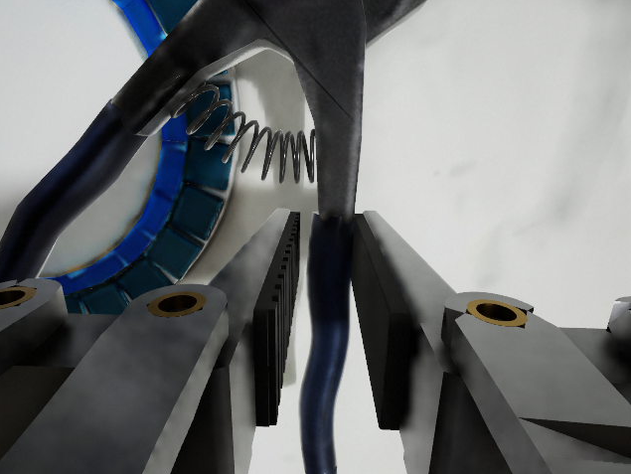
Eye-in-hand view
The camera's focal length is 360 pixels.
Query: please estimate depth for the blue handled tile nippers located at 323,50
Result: Somewhere near 0.092 m.
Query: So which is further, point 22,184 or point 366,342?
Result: That's point 22,184.
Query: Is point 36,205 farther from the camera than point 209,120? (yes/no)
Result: no
